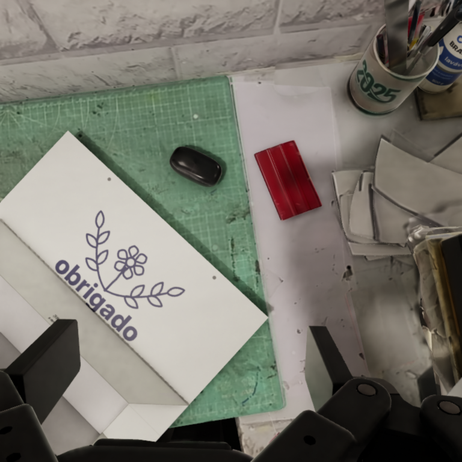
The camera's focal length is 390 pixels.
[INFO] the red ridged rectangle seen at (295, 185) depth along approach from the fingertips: 39.9 cm
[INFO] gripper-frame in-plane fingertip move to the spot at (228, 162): right 0.5 cm, up 4.8 cm
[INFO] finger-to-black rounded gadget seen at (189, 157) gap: 38.6 cm
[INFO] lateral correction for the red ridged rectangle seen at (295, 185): right
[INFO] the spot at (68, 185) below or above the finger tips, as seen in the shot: above
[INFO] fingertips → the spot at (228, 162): 41.2 cm
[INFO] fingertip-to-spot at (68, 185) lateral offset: left 20.6 cm
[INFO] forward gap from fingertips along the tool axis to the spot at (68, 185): 36.9 cm
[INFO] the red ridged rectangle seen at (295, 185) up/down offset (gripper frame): up 1.7 cm
